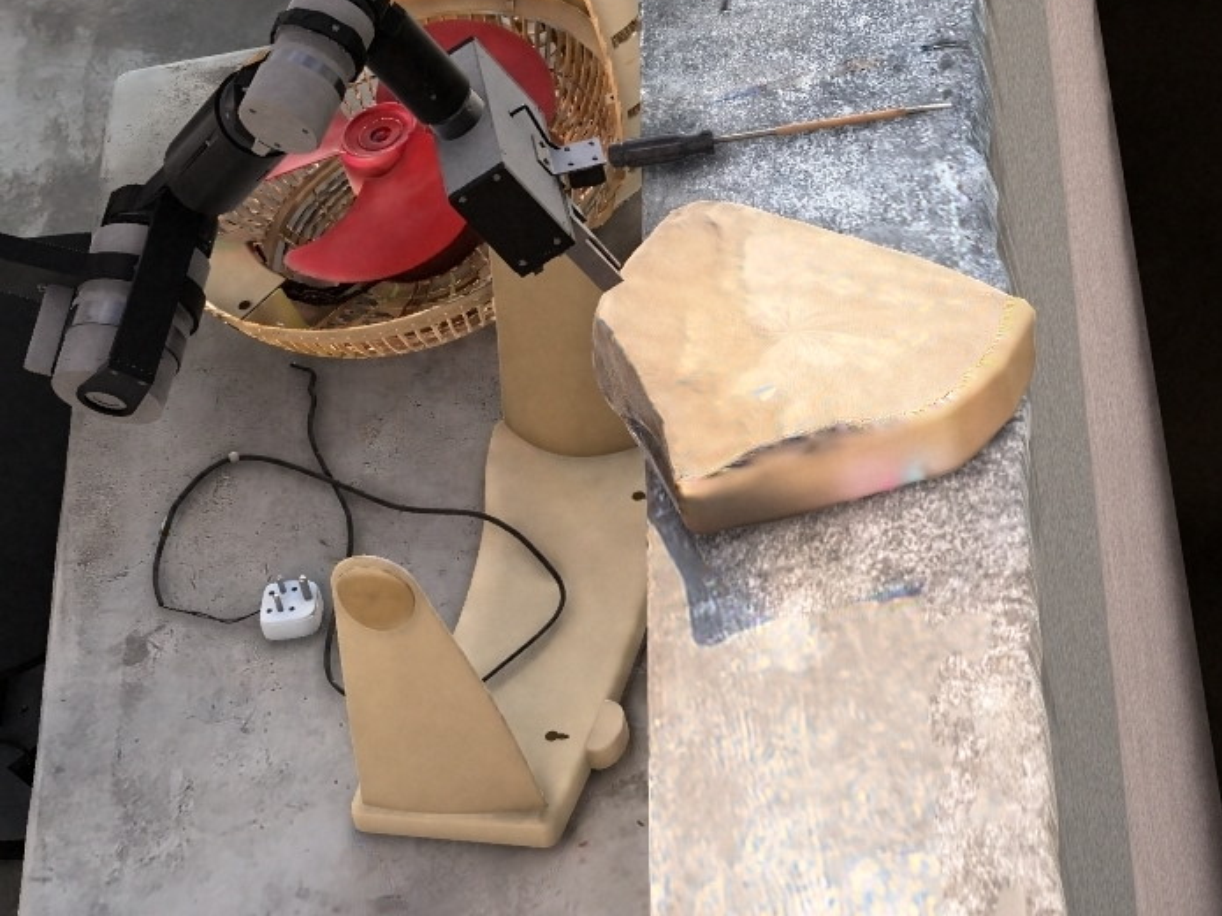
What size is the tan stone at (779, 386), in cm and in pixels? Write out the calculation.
Actual size ≈ 28.5 cm
Edges: (592, 332), (984, 446)
Apparent size = √((984 - 592)² + (446 - 332)²) = 408 px
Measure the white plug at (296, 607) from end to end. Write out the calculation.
Actual size ≈ 4.6 cm
Edges: (262, 607), (323, 607)
Apparent size = 323 - 262 = 61 px
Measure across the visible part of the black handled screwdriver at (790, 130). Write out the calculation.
Actual size ≈ 24.3 cm
Edges: (608, 156), (945, 108)
Apparent size = √((945 - 608)² + (156 - 108)²) = 340 px
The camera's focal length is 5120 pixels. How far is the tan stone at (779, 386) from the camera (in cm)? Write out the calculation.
Depth = focal length · actual size / apparent size = 5120 · 28.5 / 408 = 357.6 cm
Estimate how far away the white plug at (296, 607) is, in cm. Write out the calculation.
Depth = focal length · actual size / apparent size = 5120 · 4.6 / 61 = 386.1 cm
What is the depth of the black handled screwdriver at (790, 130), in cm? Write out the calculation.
Depth = focal length · actual size / apparent size = 5120 · 24.3 / 340 = 365.9 cm
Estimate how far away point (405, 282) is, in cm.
413.2
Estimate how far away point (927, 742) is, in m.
3.220
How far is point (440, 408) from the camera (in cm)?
408.7
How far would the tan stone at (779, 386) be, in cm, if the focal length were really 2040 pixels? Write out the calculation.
Depth = focal length · actual size / apparent size = 2040 · 28.5 / 408 = 142.5 cm
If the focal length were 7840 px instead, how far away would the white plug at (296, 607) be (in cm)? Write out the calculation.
Depth = focal length · actual size / apparent size = 7840 · 4.6 / 61 = 591.2 cm
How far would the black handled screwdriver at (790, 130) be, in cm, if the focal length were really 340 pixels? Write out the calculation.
Depth = focal length · actual size / apparent size = 340 · 24.3 / 340 = 24.3 cm
